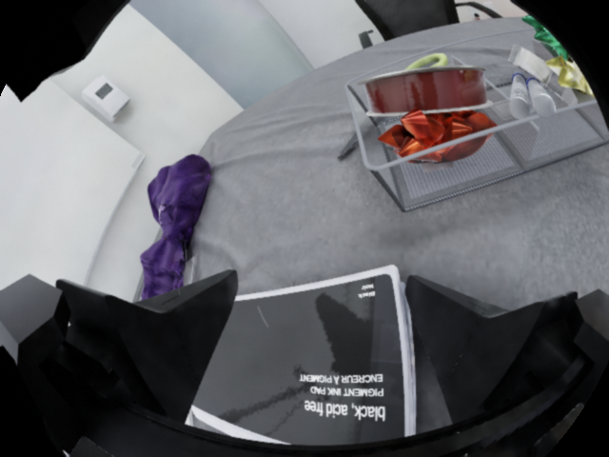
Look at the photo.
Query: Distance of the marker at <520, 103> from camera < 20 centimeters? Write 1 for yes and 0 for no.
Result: 1
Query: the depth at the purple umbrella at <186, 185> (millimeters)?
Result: Approx. 353 millimeters
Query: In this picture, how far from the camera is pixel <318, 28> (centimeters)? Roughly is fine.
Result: Approx. 112 centimeters
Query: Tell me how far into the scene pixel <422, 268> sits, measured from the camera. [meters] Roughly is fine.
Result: Approx. 0.13 meters
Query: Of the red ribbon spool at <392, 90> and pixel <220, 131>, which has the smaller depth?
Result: The red ribbon spool at <392, 90>
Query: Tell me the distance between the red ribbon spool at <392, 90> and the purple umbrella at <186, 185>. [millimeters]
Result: Approx. 352 millimeters
